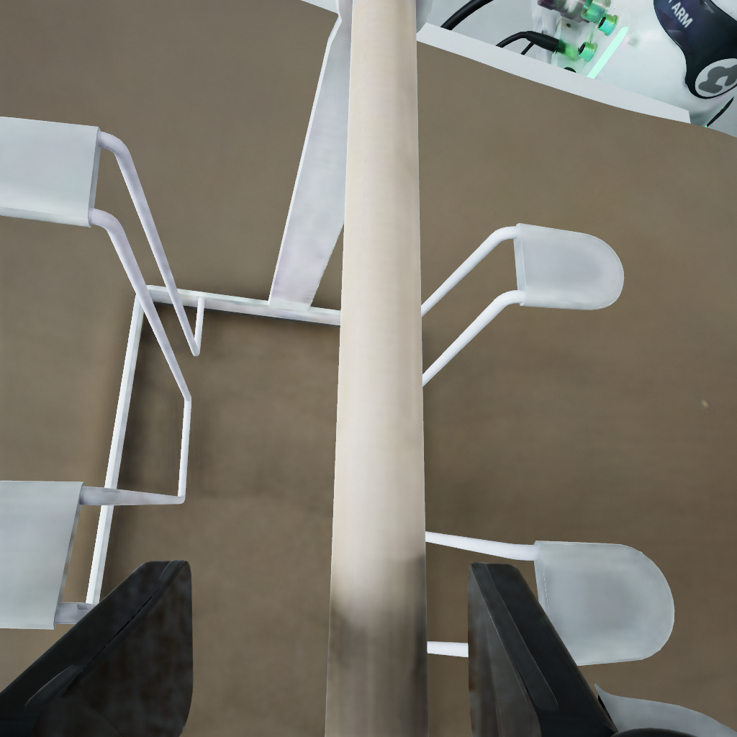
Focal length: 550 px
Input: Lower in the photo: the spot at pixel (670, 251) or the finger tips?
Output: the finger tips
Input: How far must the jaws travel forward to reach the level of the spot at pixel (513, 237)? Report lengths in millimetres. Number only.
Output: 48
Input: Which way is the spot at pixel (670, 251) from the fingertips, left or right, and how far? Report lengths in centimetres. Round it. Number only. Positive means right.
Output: 20
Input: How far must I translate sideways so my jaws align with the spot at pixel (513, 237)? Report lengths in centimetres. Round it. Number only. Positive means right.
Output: 4
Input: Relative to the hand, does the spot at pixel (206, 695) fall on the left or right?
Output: left
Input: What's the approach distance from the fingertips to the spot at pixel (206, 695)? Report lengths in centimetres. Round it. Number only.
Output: 13
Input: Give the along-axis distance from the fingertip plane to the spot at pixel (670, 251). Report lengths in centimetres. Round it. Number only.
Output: 28
